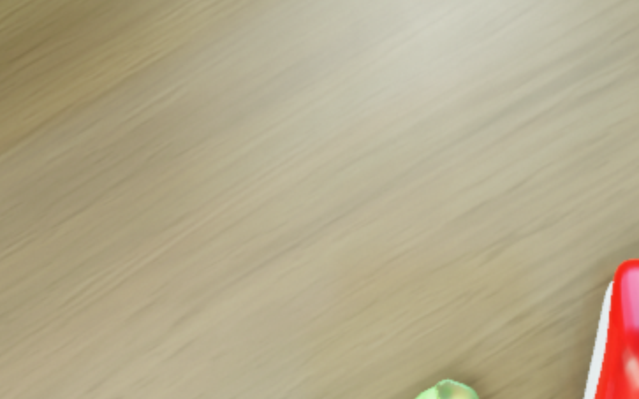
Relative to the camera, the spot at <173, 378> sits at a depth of 26.7 centimeters.
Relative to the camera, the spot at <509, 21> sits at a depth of 26.6 centimeters.
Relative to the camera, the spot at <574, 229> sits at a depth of 26.1 centimeters.
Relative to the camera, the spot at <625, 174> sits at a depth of 26.0 centimeters.
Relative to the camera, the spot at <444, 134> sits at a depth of 26.5 centimeters.
